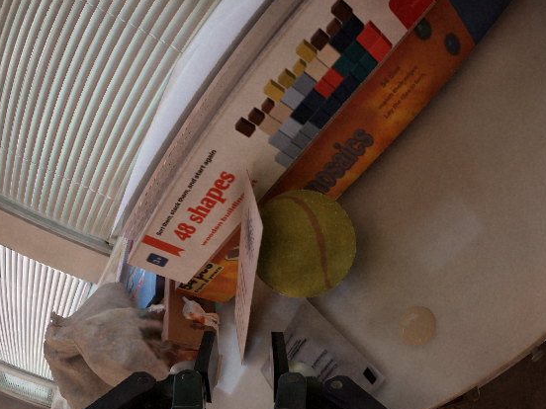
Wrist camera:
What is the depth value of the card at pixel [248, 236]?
~15.7 cm.
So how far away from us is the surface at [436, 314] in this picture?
~12.0 cm.
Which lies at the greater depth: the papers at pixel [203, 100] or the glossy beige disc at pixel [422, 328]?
The papers.
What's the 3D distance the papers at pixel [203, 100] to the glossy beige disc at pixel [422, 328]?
~15.4 cm.
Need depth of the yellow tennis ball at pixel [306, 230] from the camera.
~14.2 cm.
